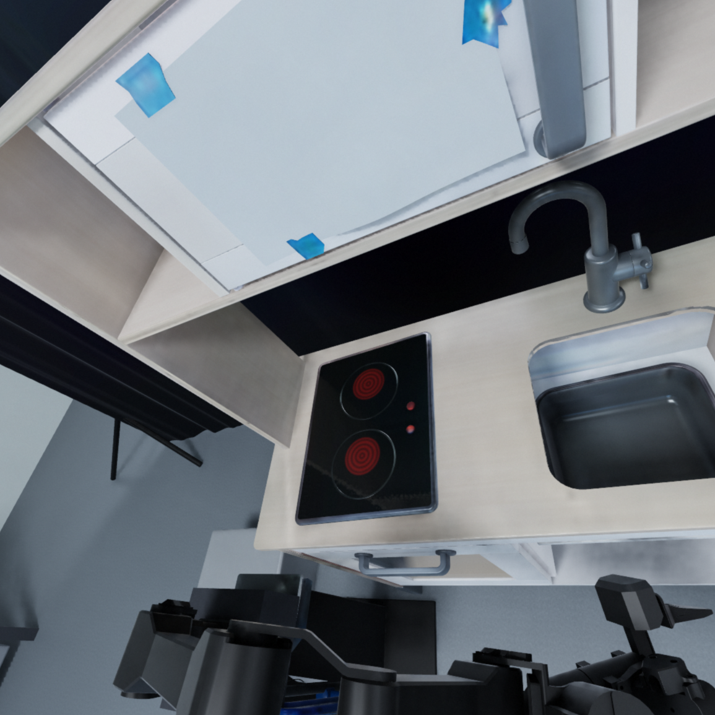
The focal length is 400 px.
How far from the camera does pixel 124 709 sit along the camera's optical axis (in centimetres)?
118.1

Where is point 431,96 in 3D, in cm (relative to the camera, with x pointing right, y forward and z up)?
(4.2, 23.1, 14.6)

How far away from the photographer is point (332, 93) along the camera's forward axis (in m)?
0.235

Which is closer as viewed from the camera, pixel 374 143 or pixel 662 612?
pixel 374 143

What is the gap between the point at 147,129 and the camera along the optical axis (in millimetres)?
261

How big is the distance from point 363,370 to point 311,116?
0.452 meters

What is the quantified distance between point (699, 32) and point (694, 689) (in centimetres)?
47.5

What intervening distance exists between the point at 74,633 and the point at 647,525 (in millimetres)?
1890

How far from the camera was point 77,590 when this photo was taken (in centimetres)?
157.6

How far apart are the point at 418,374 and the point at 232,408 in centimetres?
27.3

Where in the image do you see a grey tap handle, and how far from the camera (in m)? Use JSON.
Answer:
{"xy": [643, 254], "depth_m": 0.458}

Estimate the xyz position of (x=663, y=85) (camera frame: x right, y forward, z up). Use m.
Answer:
(0.185, 0.243, 0.164)

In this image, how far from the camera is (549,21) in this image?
178 millimetres

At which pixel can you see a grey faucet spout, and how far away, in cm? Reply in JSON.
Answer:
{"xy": [598, 229], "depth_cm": 43.4}

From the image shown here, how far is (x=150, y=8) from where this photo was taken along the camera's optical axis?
20.8 centimetres

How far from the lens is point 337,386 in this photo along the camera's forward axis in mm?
675

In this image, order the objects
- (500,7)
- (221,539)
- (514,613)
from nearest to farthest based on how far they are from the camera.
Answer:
(500,7) → (514,613) → (221,539)

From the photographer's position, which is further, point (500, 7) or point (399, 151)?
point (399, 151)

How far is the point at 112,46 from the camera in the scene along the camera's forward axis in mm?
223

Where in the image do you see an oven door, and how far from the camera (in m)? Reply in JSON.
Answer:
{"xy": [403, 569], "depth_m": 0.541}
